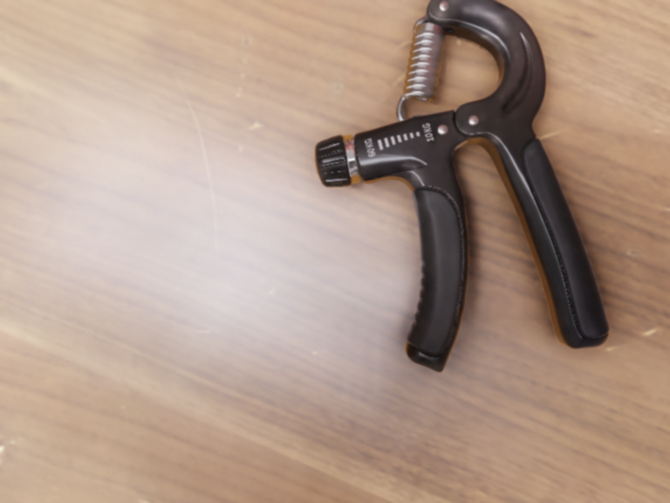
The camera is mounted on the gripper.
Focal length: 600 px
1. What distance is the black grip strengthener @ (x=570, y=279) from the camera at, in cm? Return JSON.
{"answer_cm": 23.8}
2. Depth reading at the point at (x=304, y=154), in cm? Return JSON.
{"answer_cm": 26.5}
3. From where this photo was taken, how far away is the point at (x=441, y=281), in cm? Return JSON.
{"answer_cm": 24.1}
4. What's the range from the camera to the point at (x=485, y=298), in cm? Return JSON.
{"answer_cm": 26.4}
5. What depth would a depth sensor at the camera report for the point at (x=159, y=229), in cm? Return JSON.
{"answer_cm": 26.8}
